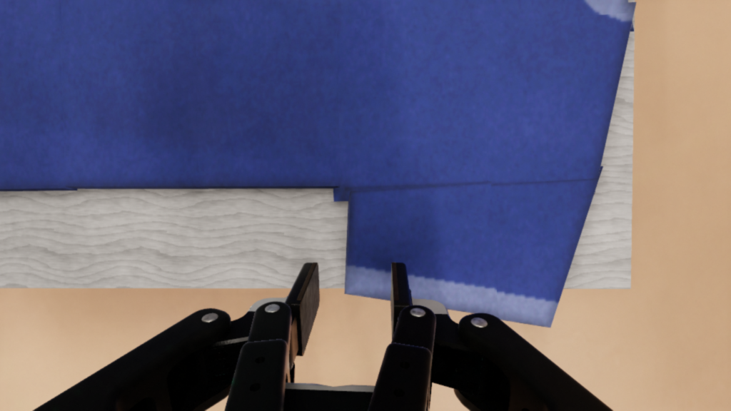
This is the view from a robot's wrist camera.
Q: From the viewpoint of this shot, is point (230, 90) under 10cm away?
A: no
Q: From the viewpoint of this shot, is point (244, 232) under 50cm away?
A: yes
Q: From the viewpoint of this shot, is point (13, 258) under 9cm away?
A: no
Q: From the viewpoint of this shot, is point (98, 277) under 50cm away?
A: yes
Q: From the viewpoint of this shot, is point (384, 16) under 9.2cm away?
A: no
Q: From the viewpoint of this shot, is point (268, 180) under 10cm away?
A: no
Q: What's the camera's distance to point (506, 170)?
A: Depth: 18cm.
